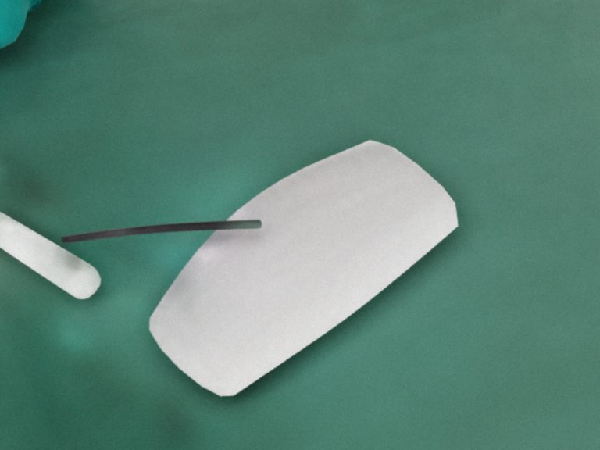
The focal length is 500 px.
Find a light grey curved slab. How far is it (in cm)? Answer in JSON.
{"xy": [301, 285], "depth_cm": 21.1}
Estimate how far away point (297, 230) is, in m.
0.226
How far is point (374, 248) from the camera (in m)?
0.224
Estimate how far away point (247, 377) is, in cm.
20.0
